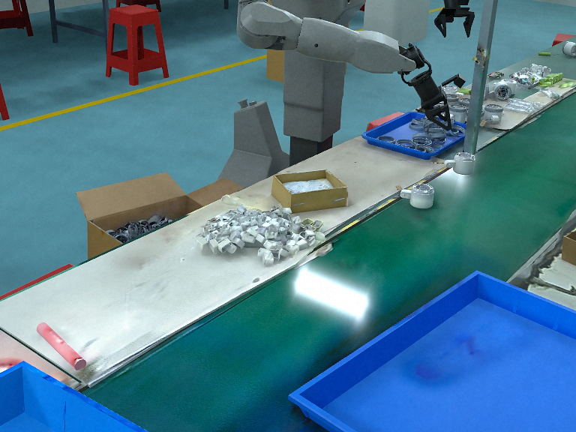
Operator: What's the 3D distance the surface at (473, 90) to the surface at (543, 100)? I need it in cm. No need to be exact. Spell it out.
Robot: sixty-nine centimetres
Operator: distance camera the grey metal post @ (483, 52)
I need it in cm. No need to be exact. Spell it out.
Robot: two hundred twenty-one centimetres
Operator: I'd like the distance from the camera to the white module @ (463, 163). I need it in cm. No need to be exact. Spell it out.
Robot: two hundred twenty centimetres
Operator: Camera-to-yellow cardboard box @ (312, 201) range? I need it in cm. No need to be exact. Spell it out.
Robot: one hundred ninety-five centimetres
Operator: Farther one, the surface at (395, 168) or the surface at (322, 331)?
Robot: the surface at (395, 168)
